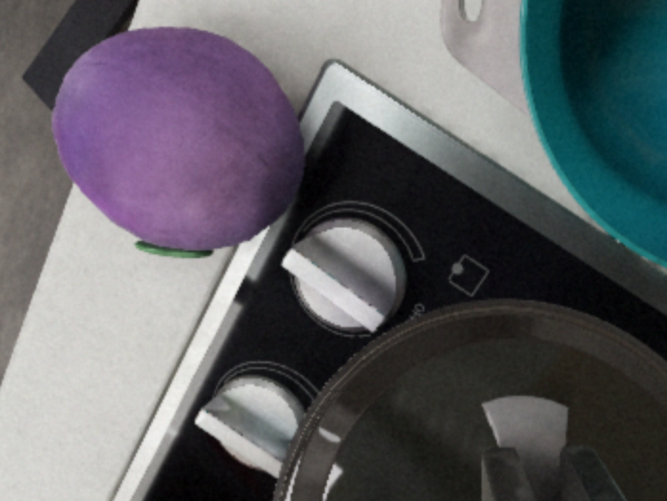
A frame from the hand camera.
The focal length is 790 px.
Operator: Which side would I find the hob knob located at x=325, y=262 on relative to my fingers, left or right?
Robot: The answer is left.
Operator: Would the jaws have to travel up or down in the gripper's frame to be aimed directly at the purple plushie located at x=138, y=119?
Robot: It's up in the gripper's frame.
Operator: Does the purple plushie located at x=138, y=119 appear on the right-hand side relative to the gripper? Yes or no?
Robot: No.
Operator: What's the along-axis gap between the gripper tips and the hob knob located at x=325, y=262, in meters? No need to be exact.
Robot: About 0.11 meters, forward only.
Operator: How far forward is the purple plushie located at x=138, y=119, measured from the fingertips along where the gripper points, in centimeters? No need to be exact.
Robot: Something like 8 centimeters.
